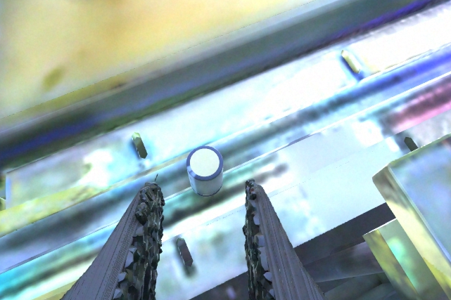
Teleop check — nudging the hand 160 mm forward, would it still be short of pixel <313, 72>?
No.

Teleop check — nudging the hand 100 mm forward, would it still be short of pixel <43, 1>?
No.

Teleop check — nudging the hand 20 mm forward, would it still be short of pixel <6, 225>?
No.

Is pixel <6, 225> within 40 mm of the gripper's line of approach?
No.

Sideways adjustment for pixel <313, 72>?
48 mm to the right.

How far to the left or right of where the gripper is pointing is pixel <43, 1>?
67 mm to the left.

